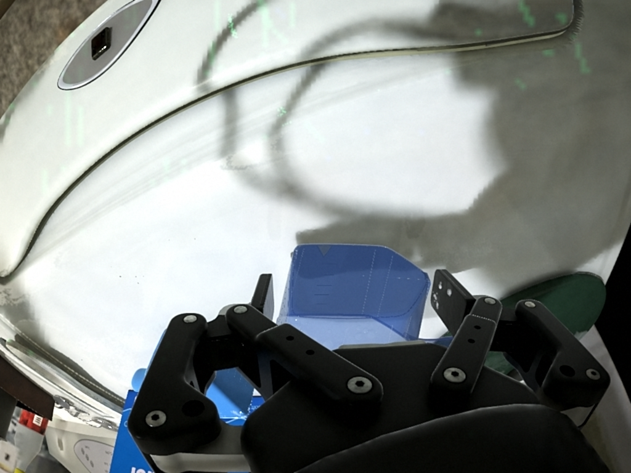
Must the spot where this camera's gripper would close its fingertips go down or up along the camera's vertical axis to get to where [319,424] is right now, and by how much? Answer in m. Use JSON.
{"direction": "down", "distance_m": 0.021}

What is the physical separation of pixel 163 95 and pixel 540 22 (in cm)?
18.6

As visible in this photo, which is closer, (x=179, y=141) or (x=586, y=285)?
(x=179, y=141)

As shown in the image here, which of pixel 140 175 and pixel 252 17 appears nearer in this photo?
pixel 252 17

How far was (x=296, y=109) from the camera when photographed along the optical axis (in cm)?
13.2

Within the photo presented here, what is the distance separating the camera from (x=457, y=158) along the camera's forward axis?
135mm

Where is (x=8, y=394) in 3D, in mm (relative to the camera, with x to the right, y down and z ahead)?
(-626, 322, 357)

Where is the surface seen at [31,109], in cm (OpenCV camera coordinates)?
(-21.9, -9.7, 15.6)

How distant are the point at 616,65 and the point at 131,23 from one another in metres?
0.272

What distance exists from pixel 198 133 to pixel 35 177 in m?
0.142

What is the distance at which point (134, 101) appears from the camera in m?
0.133

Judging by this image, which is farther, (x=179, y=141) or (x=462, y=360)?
(x=179, y=141)

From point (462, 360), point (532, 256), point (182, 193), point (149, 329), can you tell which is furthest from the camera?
point (149, 329)

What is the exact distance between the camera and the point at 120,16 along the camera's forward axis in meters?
0.132

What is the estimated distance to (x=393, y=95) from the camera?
0.121 metres

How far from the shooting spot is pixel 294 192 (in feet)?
0.481

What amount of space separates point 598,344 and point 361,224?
936mm

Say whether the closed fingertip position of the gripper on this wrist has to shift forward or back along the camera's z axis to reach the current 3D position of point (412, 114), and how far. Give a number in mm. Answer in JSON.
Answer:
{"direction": "back", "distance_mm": 48}

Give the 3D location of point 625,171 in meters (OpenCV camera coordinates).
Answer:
(0.209, -0.044, 0.134)

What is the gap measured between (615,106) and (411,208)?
0.142 m

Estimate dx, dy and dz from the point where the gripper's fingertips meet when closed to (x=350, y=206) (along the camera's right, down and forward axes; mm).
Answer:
(-4, -38, -19)

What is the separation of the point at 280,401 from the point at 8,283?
32.0cm

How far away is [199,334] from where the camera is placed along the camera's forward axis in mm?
99

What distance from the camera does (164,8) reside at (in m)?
0.125

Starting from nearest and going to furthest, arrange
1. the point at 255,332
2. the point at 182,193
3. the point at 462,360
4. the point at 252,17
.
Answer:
the point at 462,360, the point at 255,332, the point at 252,17, the point at 182,193

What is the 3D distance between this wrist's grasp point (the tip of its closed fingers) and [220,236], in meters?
0.075

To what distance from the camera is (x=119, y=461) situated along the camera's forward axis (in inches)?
9.76
